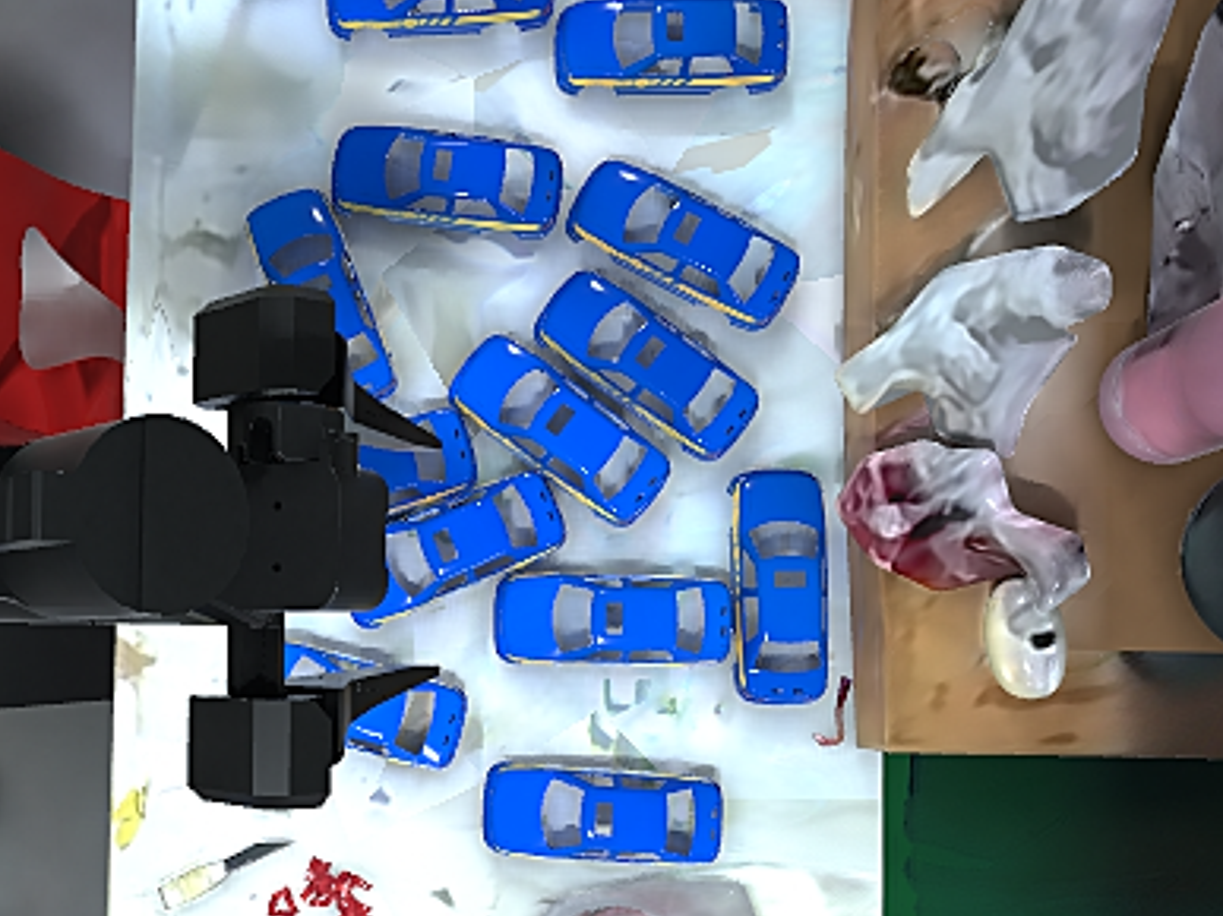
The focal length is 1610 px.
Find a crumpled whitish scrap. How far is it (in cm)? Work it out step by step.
Location: (1034, 124)
Edges: (998, 47), (1140, 135)
Size in the image = √((1140 − 998)² + (135 − 47)²) = 167 px
Physical size ≈ 9.1 cm
Depth = focal length × physical size ÷ size in the image = 1610 × 9.1 ÷ 167 = 87.7 cm
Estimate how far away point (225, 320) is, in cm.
58.5
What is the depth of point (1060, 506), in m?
0.855
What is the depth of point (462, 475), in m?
0.891
